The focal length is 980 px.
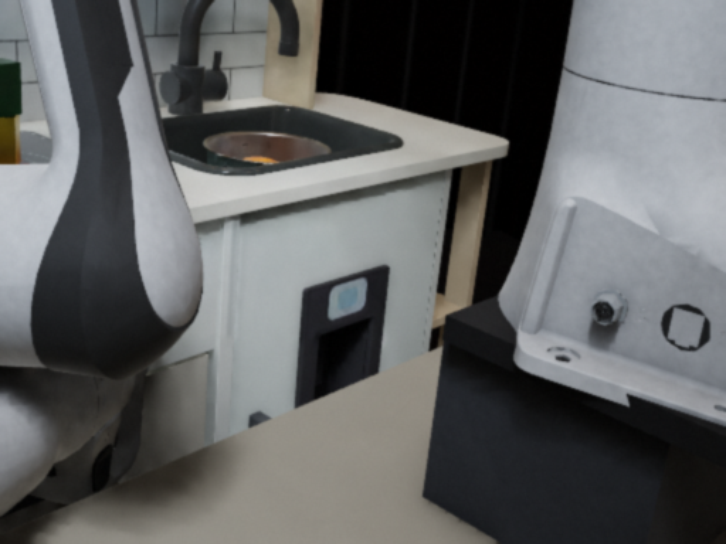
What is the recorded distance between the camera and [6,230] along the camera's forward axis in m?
0.419

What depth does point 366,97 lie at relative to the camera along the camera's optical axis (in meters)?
2.236

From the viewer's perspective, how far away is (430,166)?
2.959 feet

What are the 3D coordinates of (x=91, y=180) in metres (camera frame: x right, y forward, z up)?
(-0.114, 0.414, 0.038)

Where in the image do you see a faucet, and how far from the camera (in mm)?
(192,27), 942 mm

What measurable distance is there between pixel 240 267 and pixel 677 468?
0.392 metres

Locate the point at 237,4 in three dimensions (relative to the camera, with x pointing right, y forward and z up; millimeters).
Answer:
(-131, 1023, 278)

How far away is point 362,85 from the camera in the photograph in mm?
2230

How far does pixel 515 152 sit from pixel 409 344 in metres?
1.507

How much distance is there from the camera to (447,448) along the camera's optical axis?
0.573m

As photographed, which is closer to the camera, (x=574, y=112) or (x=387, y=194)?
(x=574, y=112)

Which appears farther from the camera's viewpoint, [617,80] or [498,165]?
[498,165]

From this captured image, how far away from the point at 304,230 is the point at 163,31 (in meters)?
0.292

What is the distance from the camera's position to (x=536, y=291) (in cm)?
50.1

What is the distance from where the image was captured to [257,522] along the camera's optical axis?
1.835 feet

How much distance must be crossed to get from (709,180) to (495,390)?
161 millimetres

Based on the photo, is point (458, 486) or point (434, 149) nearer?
point (458, 486)

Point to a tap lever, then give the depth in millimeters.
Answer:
(221, 87), 984 millimeters

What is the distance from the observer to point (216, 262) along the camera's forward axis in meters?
0.752
